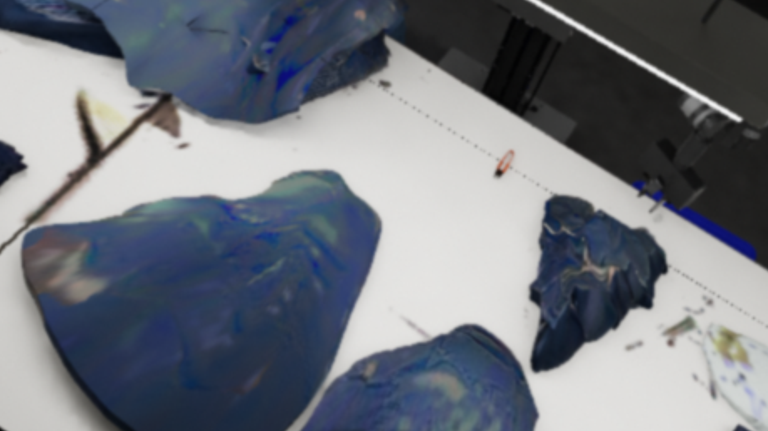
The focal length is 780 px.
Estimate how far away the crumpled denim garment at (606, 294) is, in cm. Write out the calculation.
True size: about 29.5 cm
Edges: (534, 281), (652, 303)
Size in the image = sqrt((652 - 534)^2 + (303 - 281)^2) = 120 px
Distance from the camera = focal length * true size / size in the image = 780 * 29.5 / 120 = 191.8 cm
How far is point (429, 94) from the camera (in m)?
2.02
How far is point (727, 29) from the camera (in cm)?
91.5
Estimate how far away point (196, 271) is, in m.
1.56
